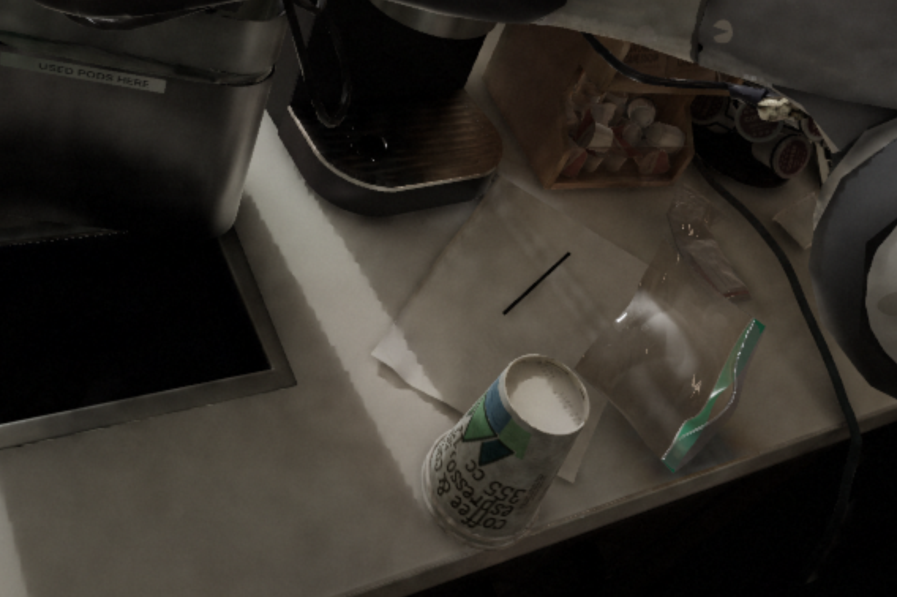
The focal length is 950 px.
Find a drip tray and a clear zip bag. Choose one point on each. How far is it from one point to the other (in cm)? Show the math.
Drip tray: pixel (412, 155), depth: about 87.2 cm
Clear zip bag: pixel (701, 352), depth: about 77.1 cm
Offset in the image plane: about 28.7 cm
Depth offset = 87.2 - 77.1 = 10.1 cm
Distance = sqrt(offset in the image plane^2 + depth offset^2) = sqrt(28.7^2 + 10.1^2) = 30.4 cm
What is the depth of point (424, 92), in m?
0.950
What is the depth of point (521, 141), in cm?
99.6
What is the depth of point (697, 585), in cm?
117.5
